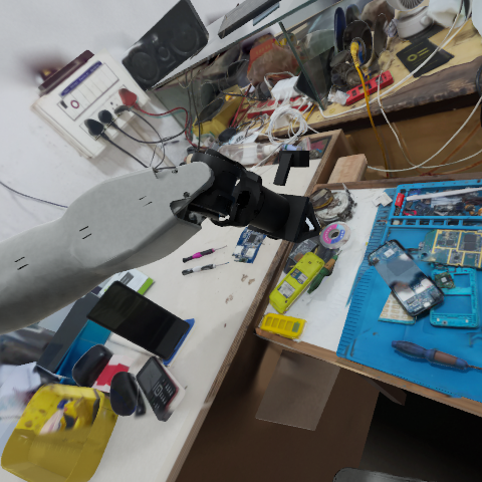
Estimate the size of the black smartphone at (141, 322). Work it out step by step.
Real size ~ 16.4 cm
Edge pixels: (100, 298), (177, 344)
Apparent size = sqrt((177 - 100)**2 + (344 - 298)**2) = 90 px
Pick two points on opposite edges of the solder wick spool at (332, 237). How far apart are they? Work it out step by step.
Real size ~ 5.8 cm
Edge pixels: (324, 246), (346, 224)
Apparent size = sqrt((346 - 324)**2 + (246 - 224)**2) = 31 px
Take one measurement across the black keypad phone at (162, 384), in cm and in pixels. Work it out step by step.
Real size ~ 6.2 cm
Edge pixels: (146, 399), (173, 376)
Apparent size = sqrt((173 - 146)**2 + (399 - 376)**2) = 35 px
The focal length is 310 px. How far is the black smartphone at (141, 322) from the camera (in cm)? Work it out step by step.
Depth = focal length * real size / apparent size = 310 * 16.4 / 90 = 56.5 cm
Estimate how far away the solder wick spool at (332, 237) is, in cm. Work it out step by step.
Depth = focal length * real size / apparent size = 310 * 5.8 / 31 = 58.0 cm
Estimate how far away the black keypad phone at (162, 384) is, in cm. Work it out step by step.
Depth = focal length * real size / apparent size = 310 * 6.2 / 35 = 54.9 cm
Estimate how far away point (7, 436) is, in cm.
67.4
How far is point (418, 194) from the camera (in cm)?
50.9
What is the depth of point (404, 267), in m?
0.446
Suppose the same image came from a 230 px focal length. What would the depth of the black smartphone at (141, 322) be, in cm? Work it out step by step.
Depth = focal length * real size / apparent size = 230 * 16.4 / 90 = 41.9 cm
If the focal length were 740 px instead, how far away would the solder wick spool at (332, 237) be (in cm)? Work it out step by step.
Depth = focal length * real size / apparent size = 740 * 5.8 / 31 = 138.5 cm
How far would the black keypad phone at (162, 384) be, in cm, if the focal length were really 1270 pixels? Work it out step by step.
Depth = focal length * real size / apparent size = 1270 * 6.2 / 35 = 225.0 cm
